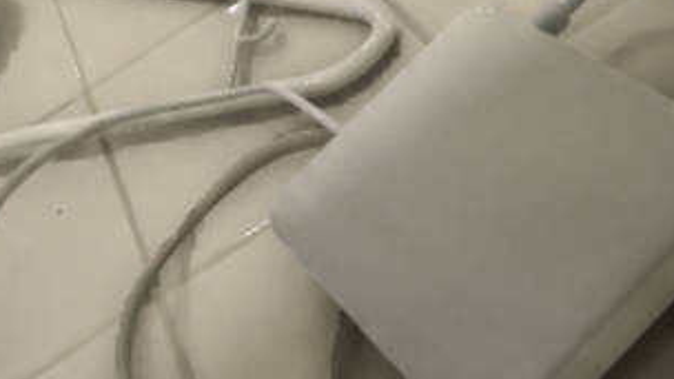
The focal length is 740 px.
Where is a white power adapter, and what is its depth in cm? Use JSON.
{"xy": [504, 260], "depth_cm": 14.8}
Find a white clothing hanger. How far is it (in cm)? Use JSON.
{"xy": [373, 49], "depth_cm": 22.9}
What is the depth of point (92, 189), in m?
0.256
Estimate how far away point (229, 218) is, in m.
0.224
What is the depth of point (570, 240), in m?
0.145
